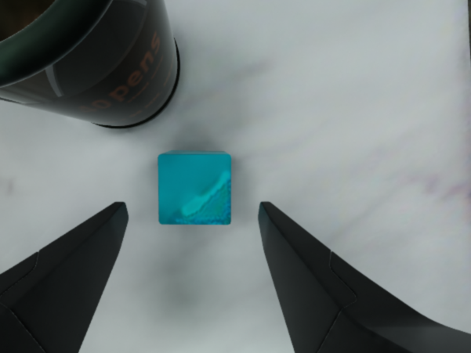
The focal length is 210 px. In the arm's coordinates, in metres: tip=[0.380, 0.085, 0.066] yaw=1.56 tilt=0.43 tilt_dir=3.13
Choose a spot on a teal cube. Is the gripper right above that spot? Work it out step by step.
Teal cube: at (183, 189)
Where the gripper would land: (194, 204)
Error right in the image ~ -0.006 m
Error up in the image ~ 0.008 m
Image right, in the arm's axes = (cos(yaw), sin(yaw)) = (cos(1.56), sin(1.56)) = (0.011, 1.000)
Image up, in the arm's axes = (-sin(yaw), cos(yaw)) = (-1.000, 0.011)
Move = error right * image right + error up * image up = -0.006 * (0.011, 1.000) + 0.008 * (-1.000, 0.011) = (-0.008, -0.006) m
New position = tip + move = (0.380, 0.085) + (-0.008, -0.006) = (0.372, 0.079) m
Distance to move = sqrt((-0.008)**2 + (-0.006)**2) = 0.010 m
Lined up (within 0.02 m)? 0.010 < 0.02, so yes
